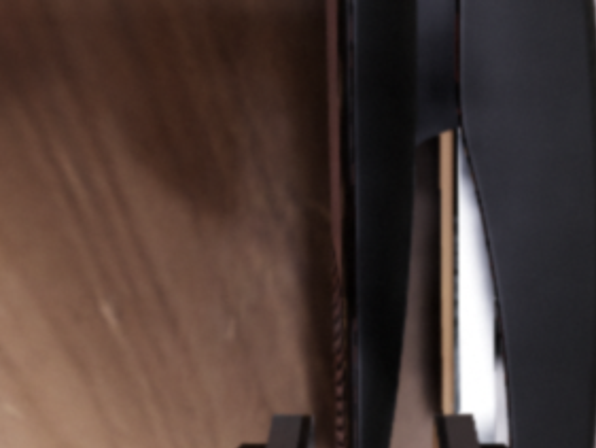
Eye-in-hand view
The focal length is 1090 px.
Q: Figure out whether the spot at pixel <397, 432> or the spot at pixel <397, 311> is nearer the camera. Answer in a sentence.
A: I'd say the spot at pixel <397, 311>.
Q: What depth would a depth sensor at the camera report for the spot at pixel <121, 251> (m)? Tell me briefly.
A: 0.235 m from the camera.
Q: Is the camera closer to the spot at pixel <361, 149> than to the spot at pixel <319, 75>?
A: yes
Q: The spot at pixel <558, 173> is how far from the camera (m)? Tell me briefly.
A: Around 0.191 m.
